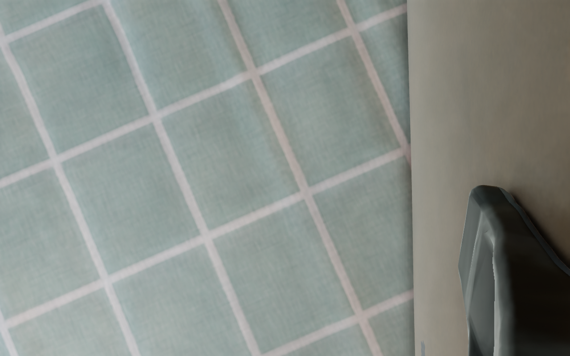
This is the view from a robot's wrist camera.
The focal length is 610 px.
Prompt: How far away from the viewer does the spot at 175,216 sit?
Response: ~217 millimetres

Prompt: How far away does the spot at 304,112 sit from the point where this was shot?
Response: ~217 millimetres

Prompt: What distance separates the spot at 303,85 from the camera?
Response: ~217 millimetres

Prompt: From this vantage point, how far off is the spot at 7,37?
Response: ~219 millimetres

